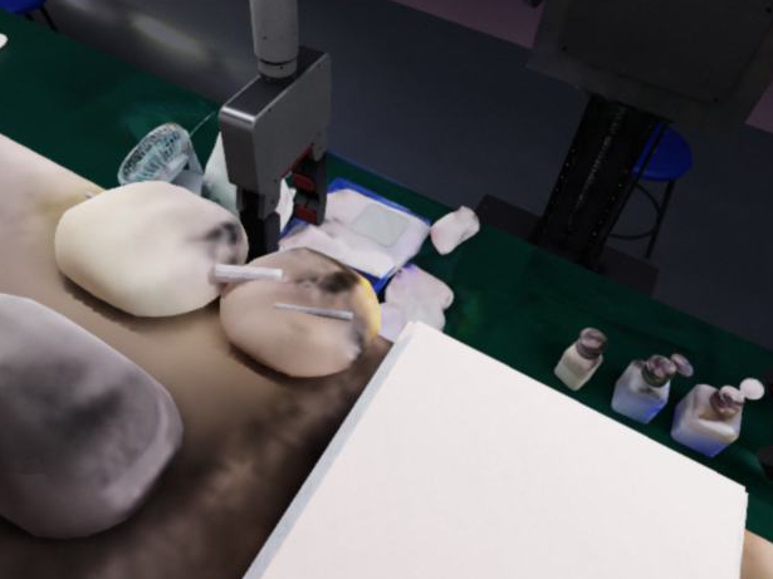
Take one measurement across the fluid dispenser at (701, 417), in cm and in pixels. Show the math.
Real size ≈ 9.7 cm
Edges: (677, 405), (738, 435)
Size in the image = √((738 - 677)² + (435 - 405)²) = 68 px
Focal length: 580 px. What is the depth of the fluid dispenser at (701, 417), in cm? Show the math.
Depth = focal length × real size / size in the image = 580 × 9.7 / 68 = 82.7 cm
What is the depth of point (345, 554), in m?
0.290
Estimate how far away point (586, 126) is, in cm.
120.8
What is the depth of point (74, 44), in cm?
142.5
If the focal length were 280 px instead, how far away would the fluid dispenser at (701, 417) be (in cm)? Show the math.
Depth = focal length × real size / size in the image = 280 × 9.7 / 68 = 39.9 cm
